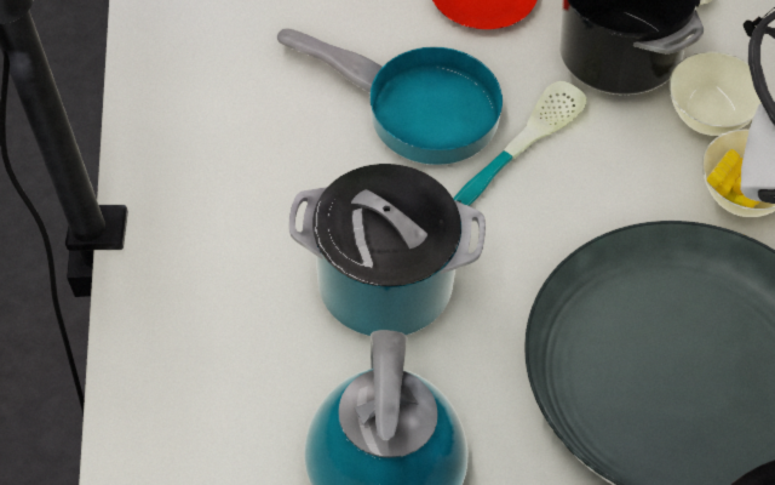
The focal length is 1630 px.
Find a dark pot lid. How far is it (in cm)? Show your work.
Location: (378, 220)
Opposite edges: (312, 224), (461, 224)
Size in pixels = 461 − 312 = 149 px
Actual size ≈ 11.3 cm
Distance = focal length × actual size / size in pixels = 1630 × 11.3 / 149 = 123.6 cm
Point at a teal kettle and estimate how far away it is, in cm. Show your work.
Location: (331, 449)
Opposite edges: (317, 407), (454, 407)
Size in pixels = 454 − 317 = 137 px
Actual size ≈ 10.0 cm
Distance = focal length × actual size / size in pixels = 1630 × 10.0 / 137 = 119.0 cm
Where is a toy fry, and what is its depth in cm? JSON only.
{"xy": [716, 176], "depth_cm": 132.3}
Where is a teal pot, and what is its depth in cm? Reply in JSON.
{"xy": [426, 304], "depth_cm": 125.5}
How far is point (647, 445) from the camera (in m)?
1.230
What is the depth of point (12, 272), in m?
2.237
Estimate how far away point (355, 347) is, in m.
1.280
